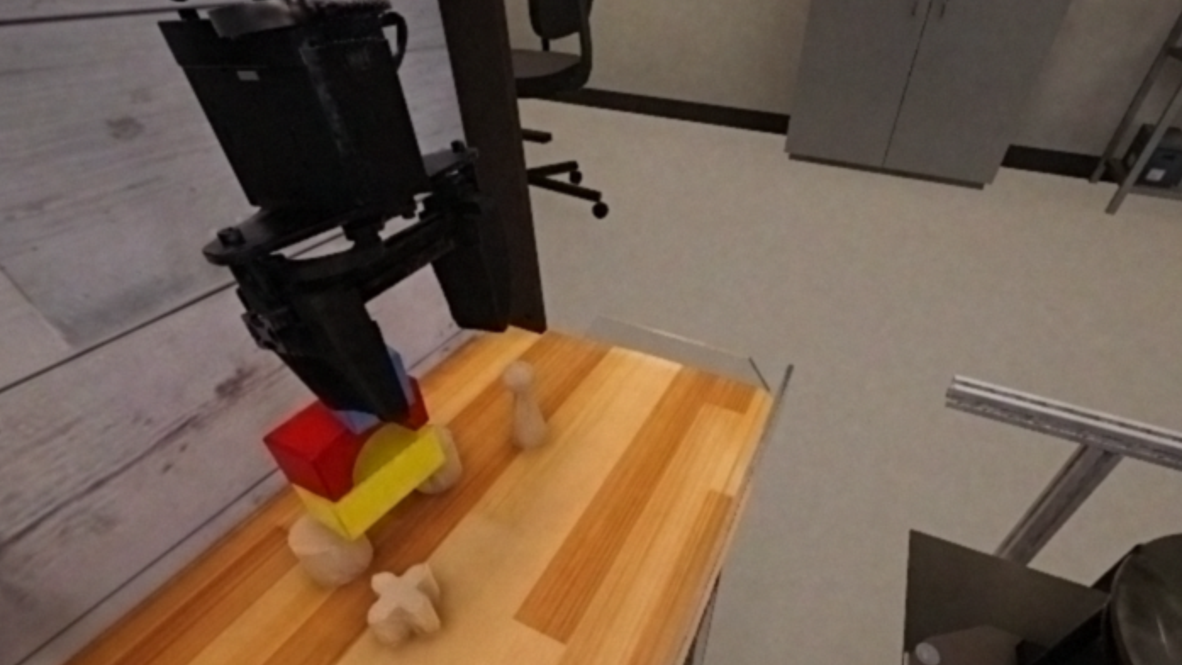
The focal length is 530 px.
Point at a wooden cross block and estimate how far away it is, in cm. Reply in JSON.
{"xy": [390, 625], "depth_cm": 23.6}
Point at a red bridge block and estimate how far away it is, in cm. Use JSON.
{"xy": [331, 460], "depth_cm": 22.6}
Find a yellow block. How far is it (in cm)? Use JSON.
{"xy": [385, 463], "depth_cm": 25.5}
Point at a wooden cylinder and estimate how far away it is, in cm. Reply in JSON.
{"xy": [340, 560], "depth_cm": 25.8}
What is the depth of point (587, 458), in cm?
33.8
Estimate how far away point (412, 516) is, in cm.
30.1
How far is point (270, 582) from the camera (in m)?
0.268
